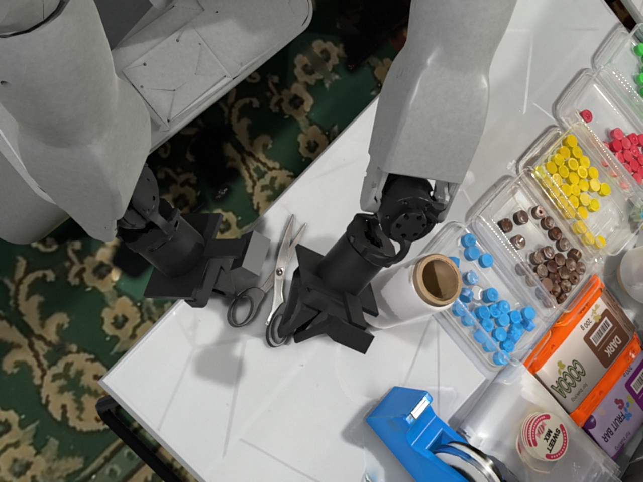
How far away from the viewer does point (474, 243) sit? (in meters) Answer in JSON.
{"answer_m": 1.50}
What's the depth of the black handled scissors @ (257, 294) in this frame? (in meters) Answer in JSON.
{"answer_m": 1.32}
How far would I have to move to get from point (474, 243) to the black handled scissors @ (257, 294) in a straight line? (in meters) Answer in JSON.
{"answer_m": 0.33}
